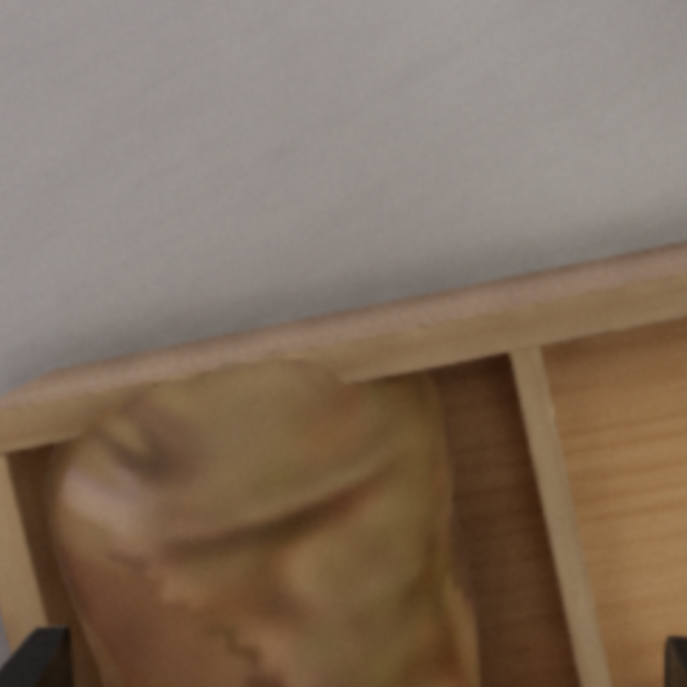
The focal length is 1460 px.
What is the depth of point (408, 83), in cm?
24.5
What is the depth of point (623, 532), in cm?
24.9
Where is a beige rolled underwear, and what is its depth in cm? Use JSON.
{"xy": [323, 662], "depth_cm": 20.7}
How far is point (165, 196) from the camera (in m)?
0.247
